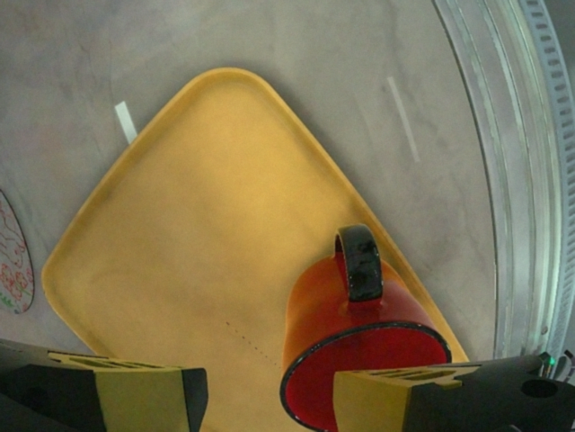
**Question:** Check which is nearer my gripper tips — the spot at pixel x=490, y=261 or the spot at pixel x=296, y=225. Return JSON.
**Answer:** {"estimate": "spot at pixel x=296, y=225"}

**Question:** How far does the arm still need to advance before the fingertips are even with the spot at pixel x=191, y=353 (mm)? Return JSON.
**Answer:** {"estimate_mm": 139}

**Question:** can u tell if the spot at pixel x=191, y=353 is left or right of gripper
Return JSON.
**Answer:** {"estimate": "left"}

